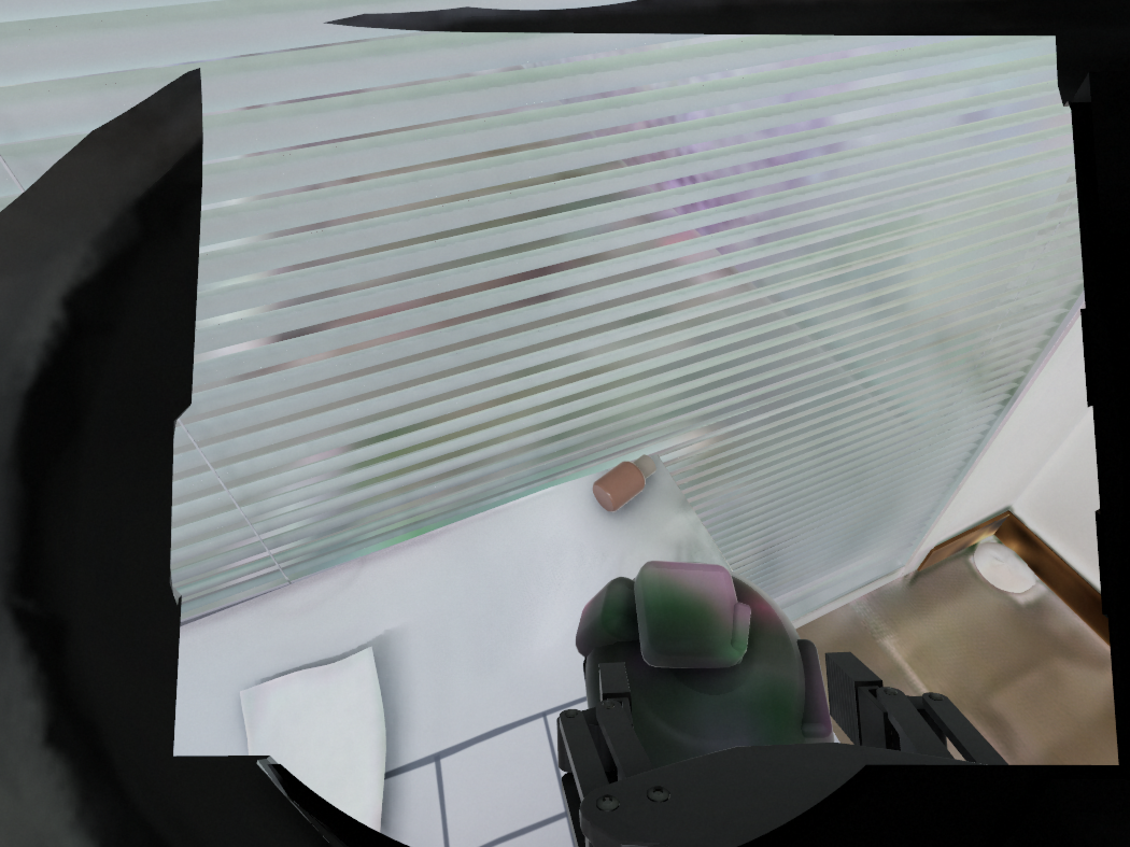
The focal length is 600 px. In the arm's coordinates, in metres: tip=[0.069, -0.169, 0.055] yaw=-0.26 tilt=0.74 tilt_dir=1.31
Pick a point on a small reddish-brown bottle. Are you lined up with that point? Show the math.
Small reddish-brown bottle: pixel (617, 478)
Spot straight below the gripper: (712, 731)
Gap right in the picture ≈ -0.009 m
Gap up in the picture ≈ 0.227 m
Picture right, in the arm's axes = (cos(yaw), sin(yaw)) = (cos(-0.26), sin(-0.26)) = (0.966, -0.257)
Picture up, in the arm's axes = (-sin(yaw), cos(yaw)) = (0.257, 0.966)
Move = gap right × picture right + gap up × picture up = -0.009 × (0.966, -0.257) + 0.227 × (0.257, 0.966) = (0.050, 0.222) m
Target = tip + move = (0.069, -0.169) + (0.050, 0.222) = (0.119, 0.053) m
Distance to move = √(0.050² + 0.222²) = 0.228 m
Lined up (within 0.02 m)? 0.228 ≥ 0.02, so no
